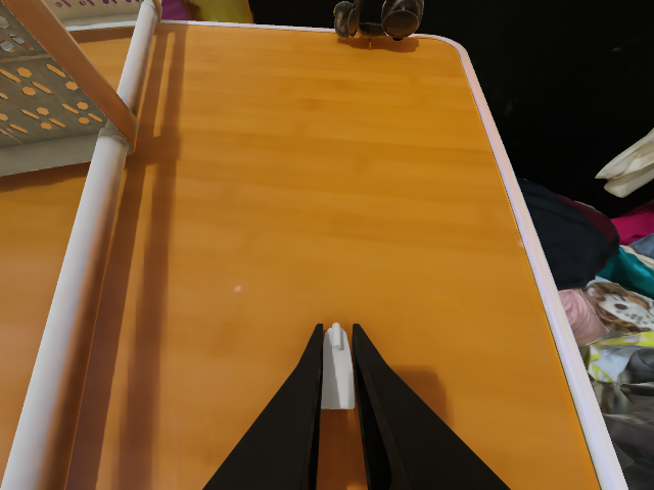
Between the black toy motorbike at (399, 22) and the cream cloth at (634, 161), which is at greater depth?
The cream cloth

Not the pixel distance, the real one: how far is the black toy motorbike at (399, 22) from the yellow patterned strip at (619, 351), in inches?
Approximately 45.2 inches

Let me know the depth of the spot at (367, 378). Give it in inches.
Approximately 3.0 inches

